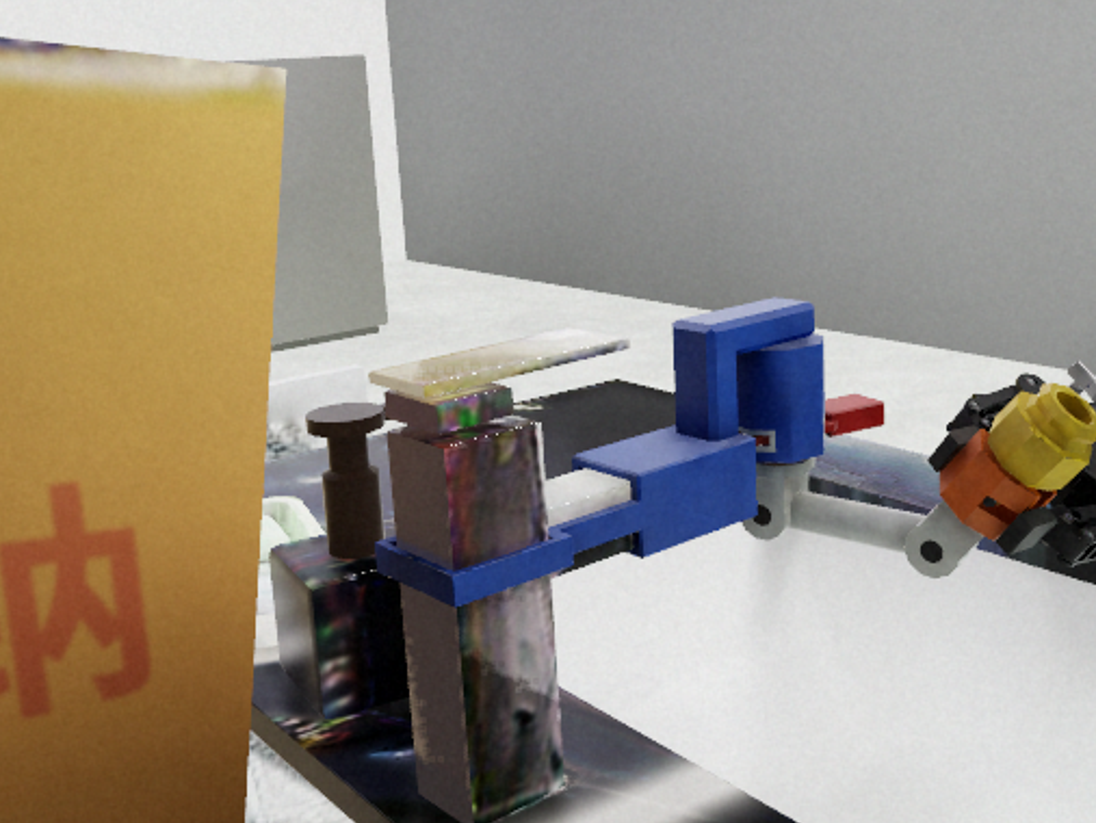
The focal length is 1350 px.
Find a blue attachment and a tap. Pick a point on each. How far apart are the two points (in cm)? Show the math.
Blue attachment: at (715, 388), depth ≈ 57.3 cm
Tap: at (473, 432), depth ≈ 48.7 cm
Gap in the image plane ≈ 9.8 cm
Depth gap = 57.3 - 48.7 = 8.6 cm
Distance = sqrt(gap in the image plane^2 + depth gap^2) = sqrt(9.8^2 + 8.6^2) = 13.0 cm
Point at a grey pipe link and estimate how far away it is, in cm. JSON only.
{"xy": [964, 523], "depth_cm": 55.8}
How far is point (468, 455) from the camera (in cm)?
47.6
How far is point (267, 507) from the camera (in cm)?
82.6
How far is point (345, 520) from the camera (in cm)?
59.9
